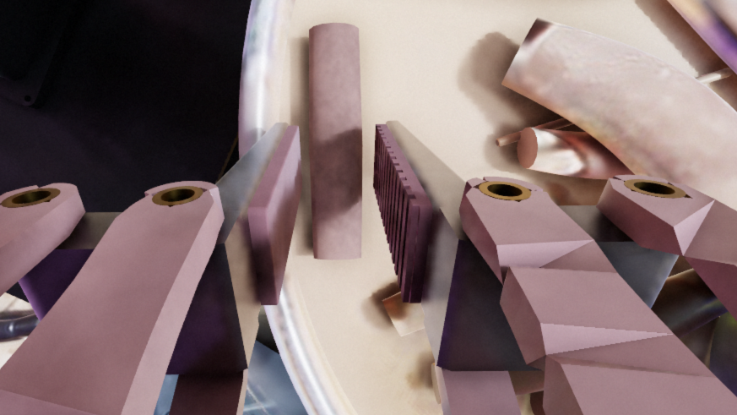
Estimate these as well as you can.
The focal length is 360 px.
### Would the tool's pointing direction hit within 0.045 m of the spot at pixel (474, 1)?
nope

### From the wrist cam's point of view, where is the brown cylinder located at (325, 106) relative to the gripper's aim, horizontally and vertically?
Just 0.004 m left and 0.013 m up.

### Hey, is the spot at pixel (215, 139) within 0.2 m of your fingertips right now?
nope

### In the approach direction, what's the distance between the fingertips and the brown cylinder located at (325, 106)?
Close to 0.013 m.

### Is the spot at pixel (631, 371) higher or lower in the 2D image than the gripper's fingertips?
In the 2D image, the spot at pixel (631, 371) appears lower than the gripper's fingertips.

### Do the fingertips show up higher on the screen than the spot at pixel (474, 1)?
Nope.

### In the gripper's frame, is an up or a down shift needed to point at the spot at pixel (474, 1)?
It's up in the gripper's frame.

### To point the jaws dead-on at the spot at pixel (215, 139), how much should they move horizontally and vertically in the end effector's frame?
You'd move 0.126 m left and 0.066 m down.

